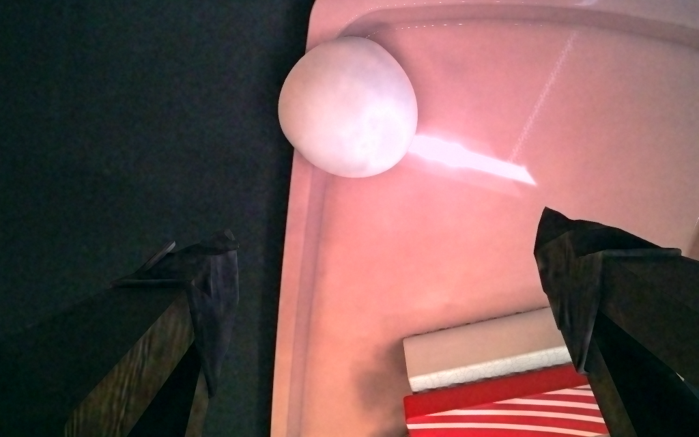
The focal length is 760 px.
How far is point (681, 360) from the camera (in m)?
0.095
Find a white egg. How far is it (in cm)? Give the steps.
Pixel: (326, 117)
Opposite edges: (300, 59), (400, 159)
Apparent size = sqrt((400 - 300)**2 + (159 - 59)**2) = 141 px
Physical size ~ 3.8 cm
Distance = focal length * physical size / apparent size = 760 * 3.8 / 141 = 20.5 cm
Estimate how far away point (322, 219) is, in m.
0.250
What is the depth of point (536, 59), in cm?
22.3
